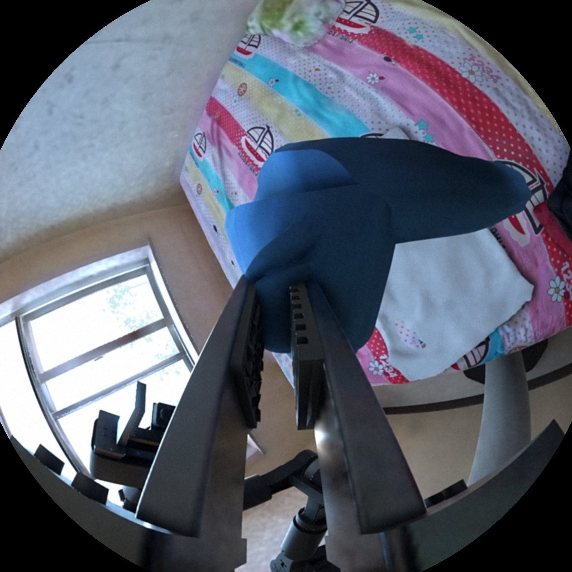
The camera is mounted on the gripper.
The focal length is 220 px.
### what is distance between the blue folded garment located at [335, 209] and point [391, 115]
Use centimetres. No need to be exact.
Just about 57cm.

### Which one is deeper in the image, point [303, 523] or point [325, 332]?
Probably point [303, 523].

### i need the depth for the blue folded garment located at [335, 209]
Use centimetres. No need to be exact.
It's about 5cm away.

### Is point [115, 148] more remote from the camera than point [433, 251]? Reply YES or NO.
YES

